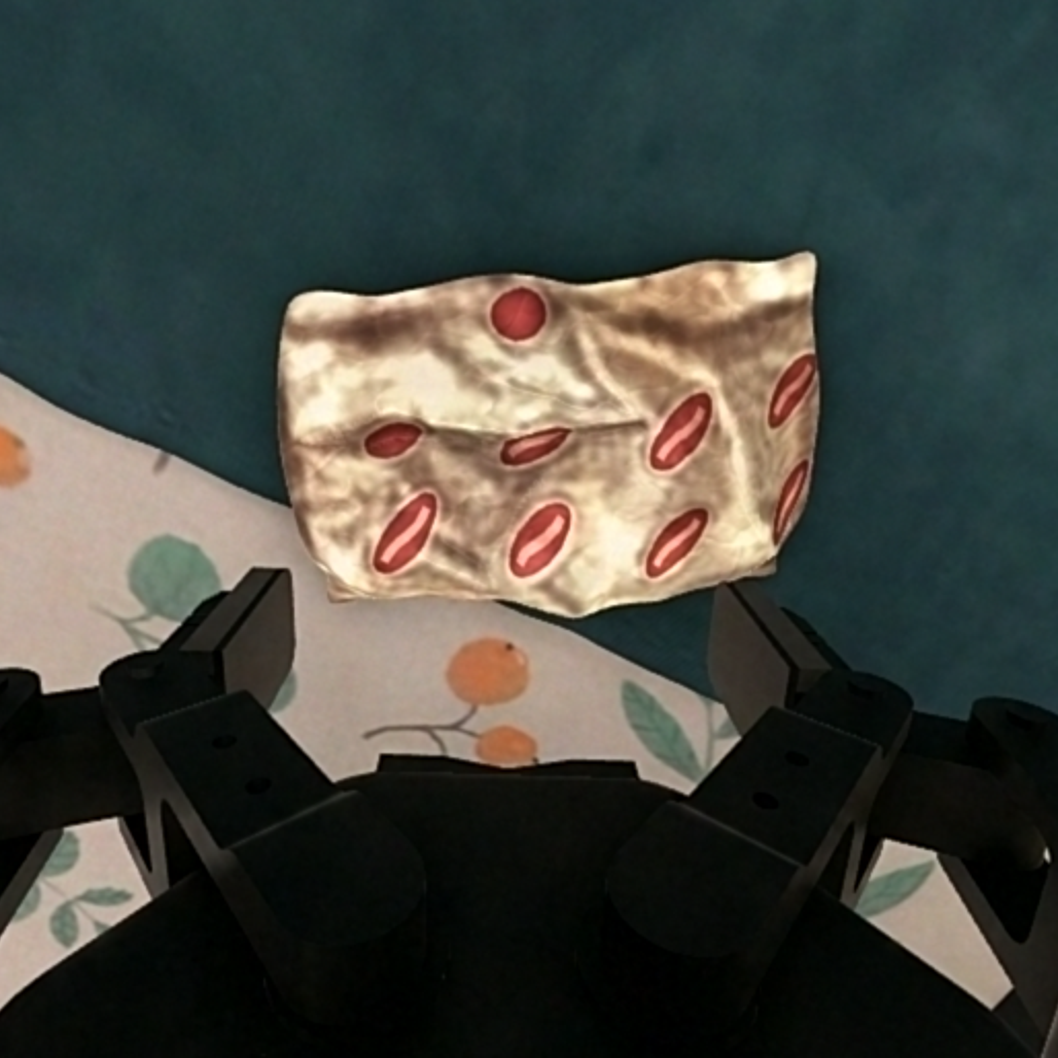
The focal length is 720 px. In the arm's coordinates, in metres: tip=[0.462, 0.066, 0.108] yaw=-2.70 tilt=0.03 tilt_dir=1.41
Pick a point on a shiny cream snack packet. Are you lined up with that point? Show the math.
Shiny cream snack packet: at (622, 499)
Spot straight below the gripper: (504, 520)
Gap right in the picture ≈ 0.032 m
Gap up in the picture ≈ 0.008 m
Picture right, in the arm's axes = (cos(yaw), sin(yaw)) = (cos(-2.70), sin(-2.70)) = (-0.904, -0.427)
Picture up, in the arm's axes = (-sin(yaw), cos(yaw)) = (0.427, -0.904)
Move = gap right × picture right + gap up × picture up = 0.032 × (-0.904, -0.427) + 0.008 × (0.427, -0.904) = (-0.026, -0.021) m
Target = tip + move = (0.462, 0.066) + (-0.026, -0.021) = (0.436, 0.045) m
Length of the move = √((-0.026)² + (-0.021)²) = 0.033 m
Lined up (within 0.02 m)? 0.033 ≥ 0.02, so no
